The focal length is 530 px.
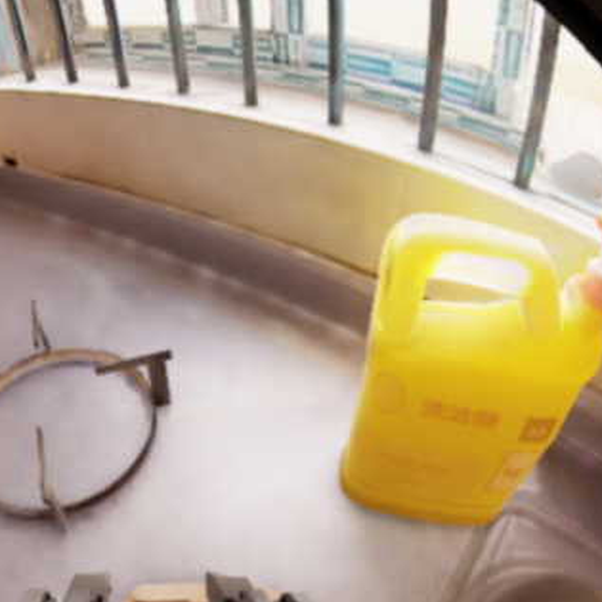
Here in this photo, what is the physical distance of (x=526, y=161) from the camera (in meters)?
0.411

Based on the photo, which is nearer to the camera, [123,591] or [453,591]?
[123,591]

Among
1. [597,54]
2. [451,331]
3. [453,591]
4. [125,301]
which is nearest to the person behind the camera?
[597,54]

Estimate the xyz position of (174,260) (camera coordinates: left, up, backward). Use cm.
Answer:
(15.1, 5.0, -62.7)

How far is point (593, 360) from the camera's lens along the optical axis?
0.284 m

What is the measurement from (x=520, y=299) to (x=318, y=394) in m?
0.245

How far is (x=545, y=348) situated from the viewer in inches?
11.22

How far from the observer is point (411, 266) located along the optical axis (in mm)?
272

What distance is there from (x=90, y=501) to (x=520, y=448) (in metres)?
0.316

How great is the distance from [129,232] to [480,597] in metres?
0.567

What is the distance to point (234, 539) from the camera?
0.360 meters

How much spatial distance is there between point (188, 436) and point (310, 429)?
0.107 m

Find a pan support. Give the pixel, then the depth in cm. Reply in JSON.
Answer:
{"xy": [104, 495], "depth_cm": 36.4}

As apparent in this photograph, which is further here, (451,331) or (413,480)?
(413,480)

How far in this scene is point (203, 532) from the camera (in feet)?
1.188

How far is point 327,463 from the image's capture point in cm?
42.3

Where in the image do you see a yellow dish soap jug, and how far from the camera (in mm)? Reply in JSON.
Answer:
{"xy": [469, 392], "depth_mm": 302}

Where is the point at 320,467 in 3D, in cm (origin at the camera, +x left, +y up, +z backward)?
(-1.9, -13.4, -42.0)

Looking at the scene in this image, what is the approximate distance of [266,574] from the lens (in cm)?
34.2
